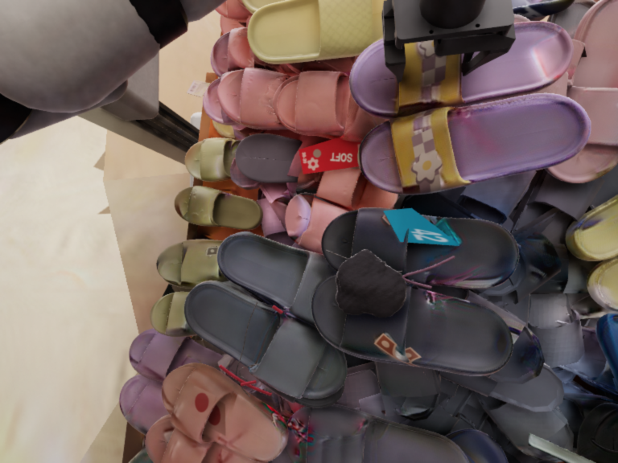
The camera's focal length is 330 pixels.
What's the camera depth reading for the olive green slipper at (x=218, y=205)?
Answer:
Its depth is about 75.9 centimeters.
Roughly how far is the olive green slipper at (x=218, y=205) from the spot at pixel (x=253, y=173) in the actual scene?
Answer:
Just about 14.1 centimeters.
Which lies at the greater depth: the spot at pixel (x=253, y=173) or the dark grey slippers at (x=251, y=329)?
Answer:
The spot at pixel (x=253, y=173).
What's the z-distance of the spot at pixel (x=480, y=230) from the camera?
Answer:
It's roughly 43.4 centimeters from the lens.
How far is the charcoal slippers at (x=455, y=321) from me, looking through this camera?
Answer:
The depth is 43.6 centimeters.
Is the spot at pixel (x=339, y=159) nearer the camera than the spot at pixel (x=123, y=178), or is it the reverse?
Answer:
It looks like the spot at pixel (x=339, y=159) is nearer.
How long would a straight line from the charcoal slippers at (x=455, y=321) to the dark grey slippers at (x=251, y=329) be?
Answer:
The distance is about 29.8 centimeters.
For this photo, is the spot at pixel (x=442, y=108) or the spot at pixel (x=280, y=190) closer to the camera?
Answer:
Going with the spot at pixel (x=442, y=108).
